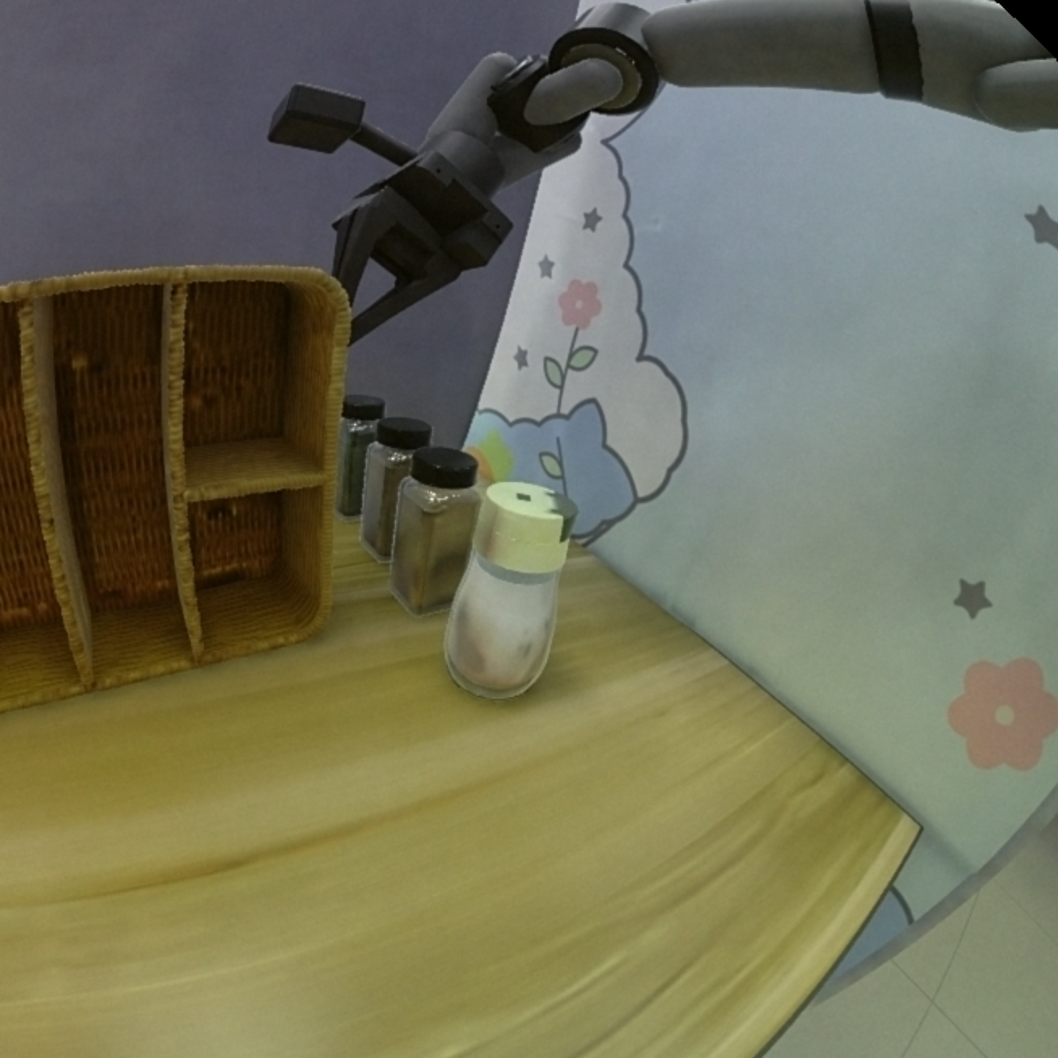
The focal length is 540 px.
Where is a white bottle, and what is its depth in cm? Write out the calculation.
Pixel: (494, 647)
Opposite edges: (449, 615), (551, 639)
Apparent size = sqrt((551 - 449)^2 + (639 - 615)^2) = 105 px
Physical size: about 5.7 cm
Depth = focal length * physical size / apparent size = 540 * 5.7 / 105 = 29.3 cm
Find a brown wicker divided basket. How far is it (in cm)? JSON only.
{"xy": [118, 518], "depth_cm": 27.2}
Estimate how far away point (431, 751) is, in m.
0.265
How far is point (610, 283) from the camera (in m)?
0.439
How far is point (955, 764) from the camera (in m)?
0.238
